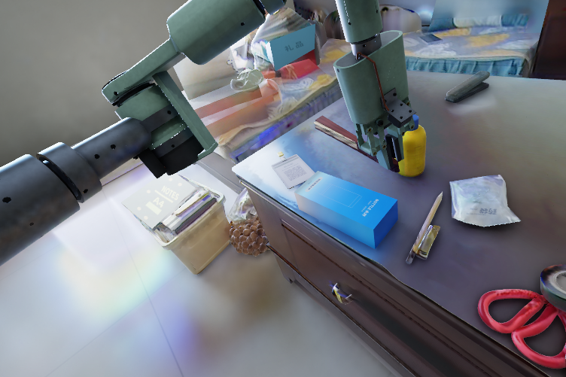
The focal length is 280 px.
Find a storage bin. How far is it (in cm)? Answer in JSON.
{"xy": [187, 231], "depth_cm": 102.8}
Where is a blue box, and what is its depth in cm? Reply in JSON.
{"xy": [372, 226], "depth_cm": 44.1}
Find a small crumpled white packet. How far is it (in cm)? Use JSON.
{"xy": [469, 194], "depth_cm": 46.8}
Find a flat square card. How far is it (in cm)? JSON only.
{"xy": [292, 177], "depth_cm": 67.7}
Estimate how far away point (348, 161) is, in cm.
67.3
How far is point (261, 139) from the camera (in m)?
1.151
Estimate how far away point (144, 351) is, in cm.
95.7
